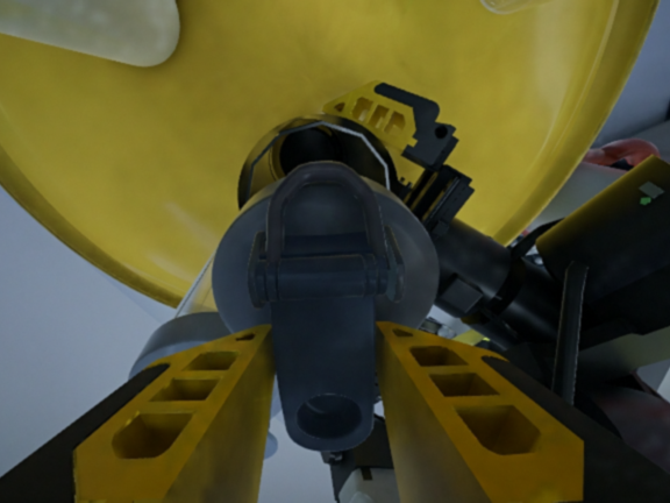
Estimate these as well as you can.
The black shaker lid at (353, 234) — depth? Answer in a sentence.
Along the camera's viewing axis, the black shaker lid at (353, 234) is 8.6 centimetres out.
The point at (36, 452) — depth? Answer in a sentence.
Along the camera's viewing axis, the point at (36, 452) is 3.8 centimetres out.
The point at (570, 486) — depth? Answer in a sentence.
Along the camera's viewing axis, the point at (570, 486) is 3.4 centimetres out.
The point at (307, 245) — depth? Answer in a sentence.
Along the camera's viewing axis, the point at (307, 245) is 8.0 centimetres out.
